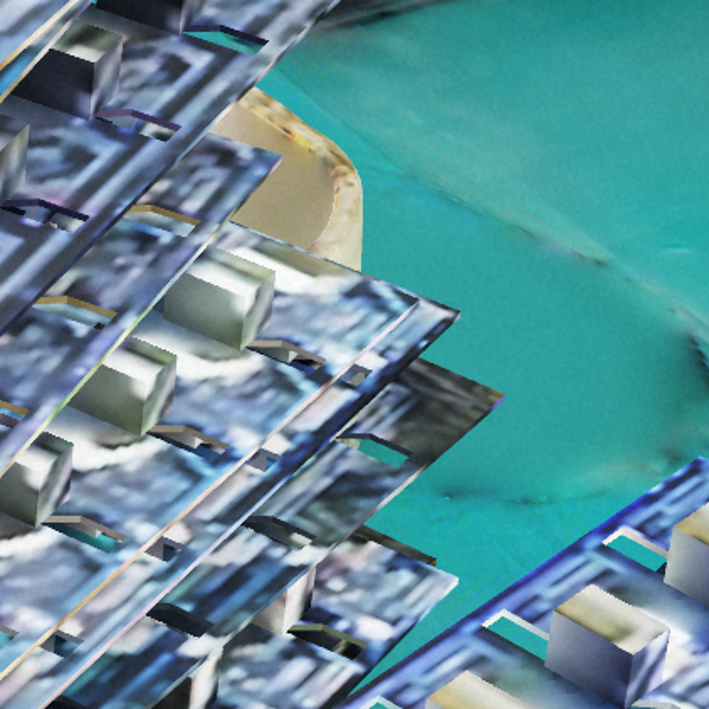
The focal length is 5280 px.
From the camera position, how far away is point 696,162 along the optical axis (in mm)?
987

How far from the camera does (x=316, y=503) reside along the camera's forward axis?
681 mm

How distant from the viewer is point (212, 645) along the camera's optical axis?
0.654 metres

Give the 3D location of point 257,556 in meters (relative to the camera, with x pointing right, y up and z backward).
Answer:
(-0.012, -0.026, -0.670)

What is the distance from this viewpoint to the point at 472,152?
38.65 inches

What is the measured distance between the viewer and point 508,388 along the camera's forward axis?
91.7 centimetres

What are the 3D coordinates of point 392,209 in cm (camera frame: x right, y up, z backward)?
(0.7, 2.6, -96.2)

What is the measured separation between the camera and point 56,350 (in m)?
0.628

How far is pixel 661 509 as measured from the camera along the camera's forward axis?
647 mm

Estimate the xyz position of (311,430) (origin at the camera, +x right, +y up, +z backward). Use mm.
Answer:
(-5, -10, -676)

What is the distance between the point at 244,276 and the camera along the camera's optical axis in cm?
67.0

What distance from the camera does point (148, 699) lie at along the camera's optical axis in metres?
0.644
